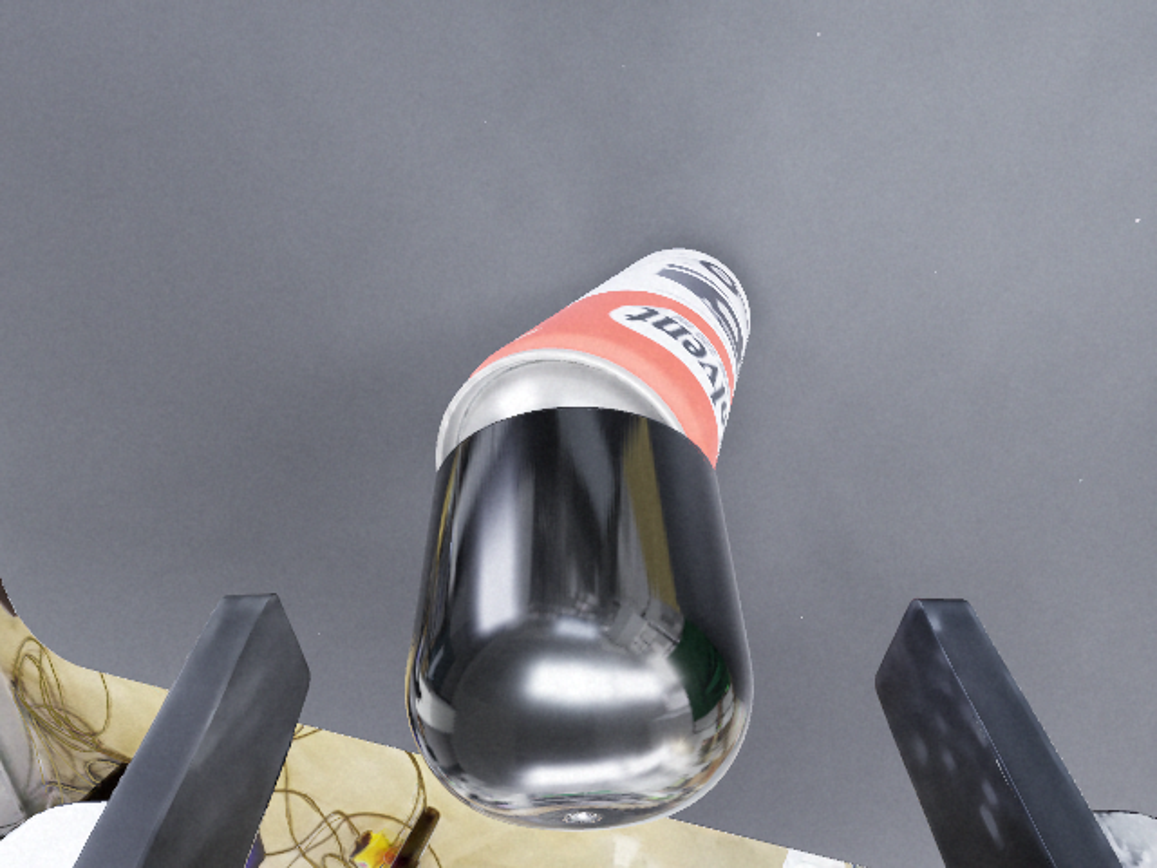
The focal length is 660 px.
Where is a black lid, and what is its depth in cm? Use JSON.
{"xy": [592, 662], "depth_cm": 7.8}
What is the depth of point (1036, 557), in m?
0.240
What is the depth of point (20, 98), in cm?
29.4
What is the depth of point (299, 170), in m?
0.268
